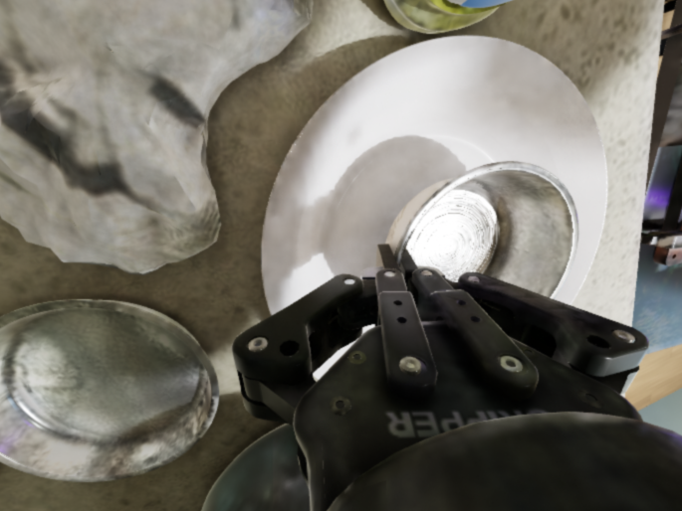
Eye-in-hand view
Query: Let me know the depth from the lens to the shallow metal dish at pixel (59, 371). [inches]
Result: 7.0 inches
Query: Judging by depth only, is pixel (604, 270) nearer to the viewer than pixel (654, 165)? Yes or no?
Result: yes
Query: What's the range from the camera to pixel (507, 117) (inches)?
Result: 6.9 inches
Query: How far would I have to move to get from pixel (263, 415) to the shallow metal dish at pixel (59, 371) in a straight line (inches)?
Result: 7.1 inches
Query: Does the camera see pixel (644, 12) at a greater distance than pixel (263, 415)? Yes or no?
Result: yes
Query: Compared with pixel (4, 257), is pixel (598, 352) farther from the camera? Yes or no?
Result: no
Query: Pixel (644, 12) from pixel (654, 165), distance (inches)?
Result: 7.9 inches
